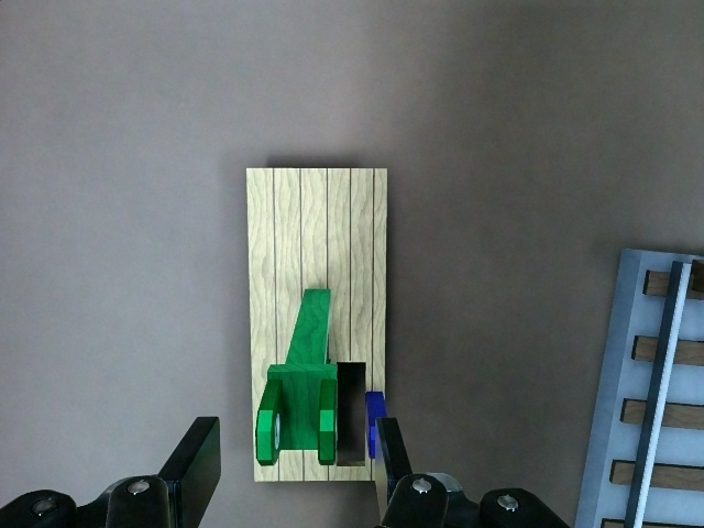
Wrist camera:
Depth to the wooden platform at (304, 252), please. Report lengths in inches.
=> 11.3in.
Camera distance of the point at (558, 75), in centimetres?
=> 30.1cm.
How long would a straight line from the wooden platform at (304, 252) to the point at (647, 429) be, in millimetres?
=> 253mm.
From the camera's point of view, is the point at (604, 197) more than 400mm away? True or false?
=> False.
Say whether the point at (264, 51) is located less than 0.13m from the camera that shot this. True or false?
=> False.
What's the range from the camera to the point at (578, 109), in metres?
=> 0.304m.
